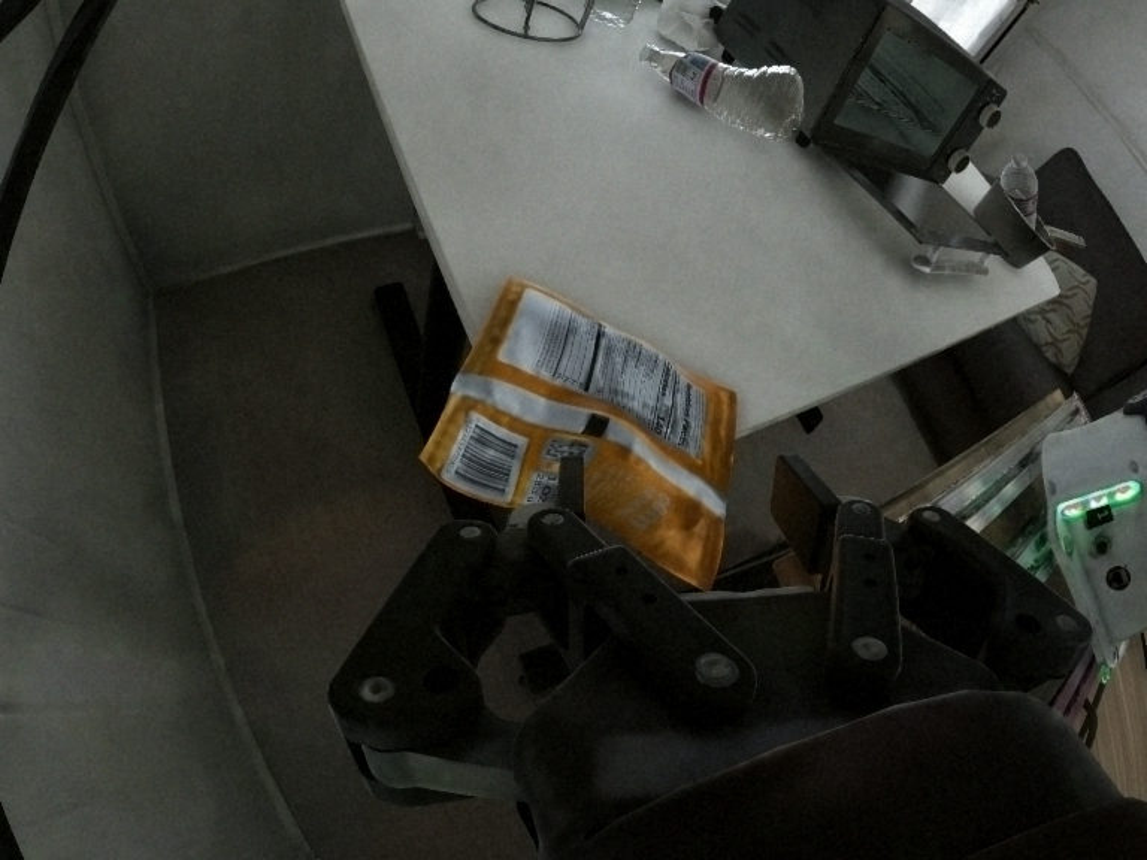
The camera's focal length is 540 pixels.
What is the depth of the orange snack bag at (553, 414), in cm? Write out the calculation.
True size ≈ 14.6 cm
Edge pixels: (460, 370), (727, 496)
Size in pixels = √((727 − 460)² + (496 − 370)²) = 295 px
Depth = focal length × true size ÷ size in pixels = 540 × 14.6 ÷ 295 = 26.7 cm
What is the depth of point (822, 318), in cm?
39.1
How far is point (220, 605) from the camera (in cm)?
78.2
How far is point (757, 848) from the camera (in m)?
0.031
